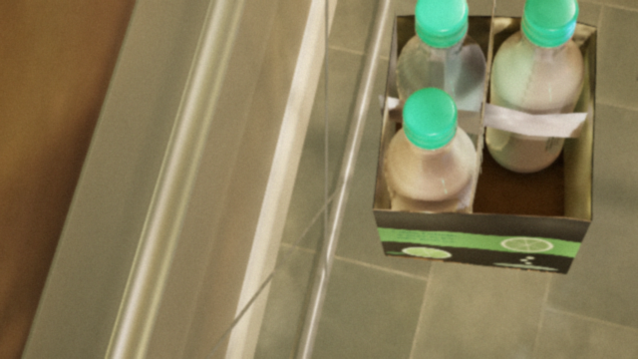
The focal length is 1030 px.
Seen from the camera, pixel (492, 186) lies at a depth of 630 millimetres.
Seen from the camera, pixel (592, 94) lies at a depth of 532 millimetres.
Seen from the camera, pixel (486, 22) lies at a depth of 551 millimetres.
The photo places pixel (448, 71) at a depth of 525 millimetres.
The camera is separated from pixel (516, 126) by 555 millimetres.
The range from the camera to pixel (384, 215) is 527 millimetres.
